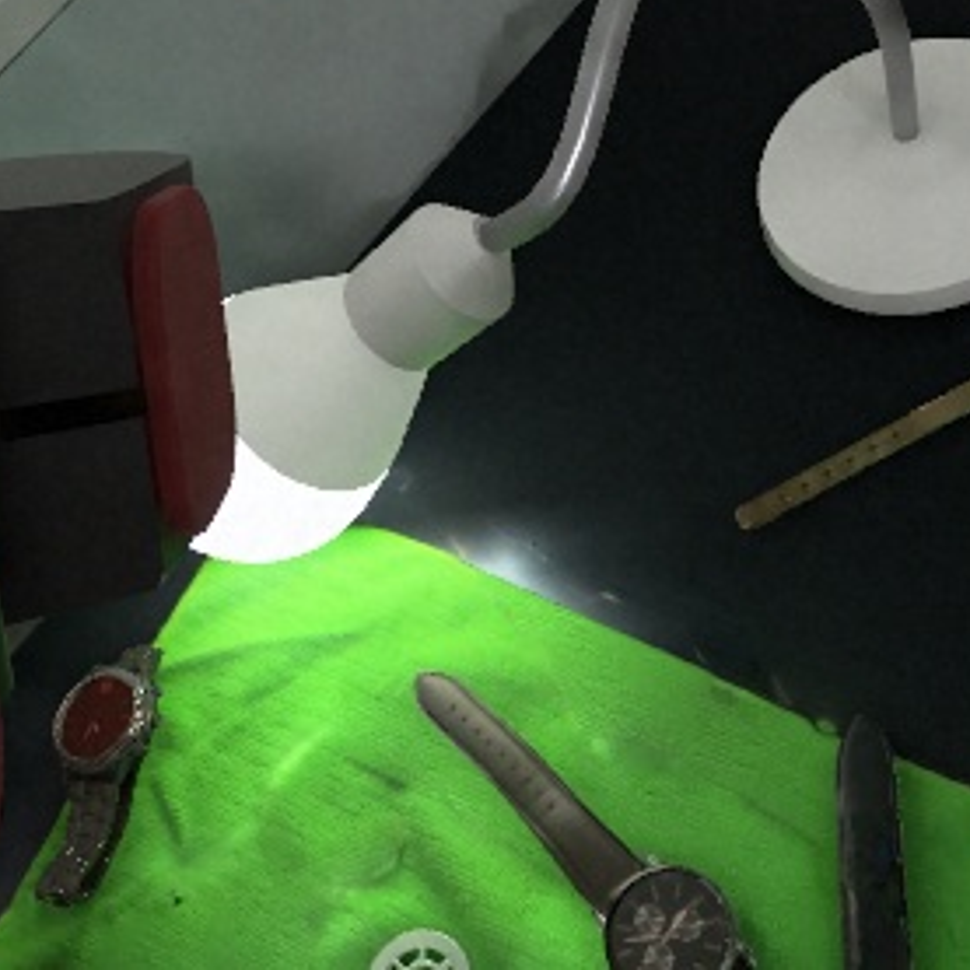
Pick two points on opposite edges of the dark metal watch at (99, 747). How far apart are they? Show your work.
Actual size ~ 9.9 cm
Edges: (44, 903), (135, 648)
Size in pixels = sqrt((135 - 44)**2 + (903 - 648)**2) = 271 px
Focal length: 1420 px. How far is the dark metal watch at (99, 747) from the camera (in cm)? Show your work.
Depth = focal length * actual size / size in pixels = 1420 * 9.9 / 271 = 51.9 cm
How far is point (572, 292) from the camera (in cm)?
56.1
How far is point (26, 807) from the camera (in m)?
0.534
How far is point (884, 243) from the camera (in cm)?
50.2
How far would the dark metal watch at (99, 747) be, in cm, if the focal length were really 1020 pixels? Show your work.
Depth = focal length * actual size / size in pixels = 1020 * 9.9 / 271 = 37.3 cm
